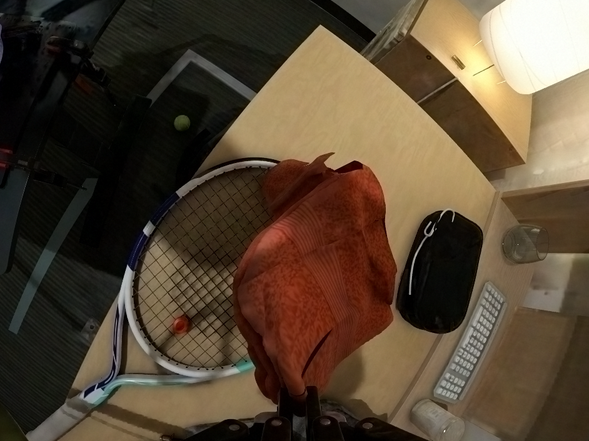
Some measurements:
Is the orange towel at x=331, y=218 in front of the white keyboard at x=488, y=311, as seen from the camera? yes
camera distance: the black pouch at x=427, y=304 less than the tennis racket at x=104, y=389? no
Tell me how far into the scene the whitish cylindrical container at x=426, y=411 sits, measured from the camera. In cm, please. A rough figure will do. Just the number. 46
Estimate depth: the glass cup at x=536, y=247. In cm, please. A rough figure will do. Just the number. 48
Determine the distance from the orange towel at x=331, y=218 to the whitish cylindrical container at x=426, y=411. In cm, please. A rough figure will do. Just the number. 49
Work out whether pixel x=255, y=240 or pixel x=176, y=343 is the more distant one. pixel x=176, y=343
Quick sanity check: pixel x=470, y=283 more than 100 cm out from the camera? no
